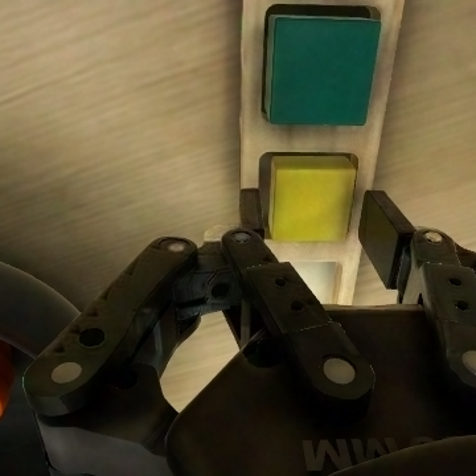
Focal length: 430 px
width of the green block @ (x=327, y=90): 3.7 centimeters
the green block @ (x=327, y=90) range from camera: 14.5 centimeters
